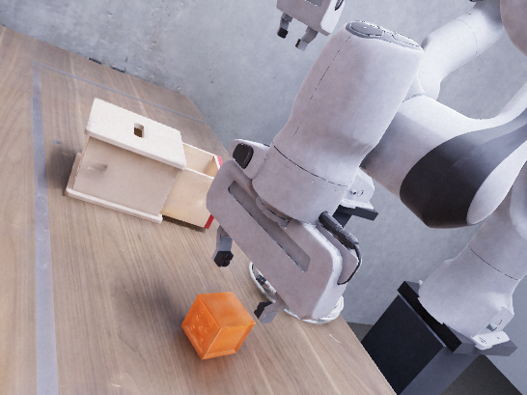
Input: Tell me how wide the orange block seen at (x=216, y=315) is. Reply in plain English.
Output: I'd put it at 73 mm.
